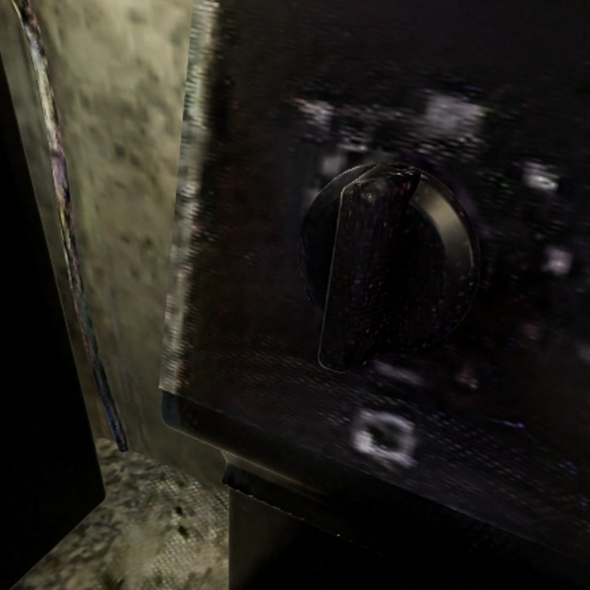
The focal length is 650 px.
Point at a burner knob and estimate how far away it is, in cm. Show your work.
Position in the image: (398, 251)
Endpoints: (369, 164), (408, 352)
Apparent span = √((408 - 369)² + (352 - 164)²) = 192 px
Physical span ≈ 4.3 cm
Distance from the camera = focal length × physical span / apparent span = 650 × 4.3 / 192 = 14.6 cm
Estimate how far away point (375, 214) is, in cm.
12.4
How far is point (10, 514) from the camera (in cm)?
33.7
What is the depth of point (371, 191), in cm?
12.3
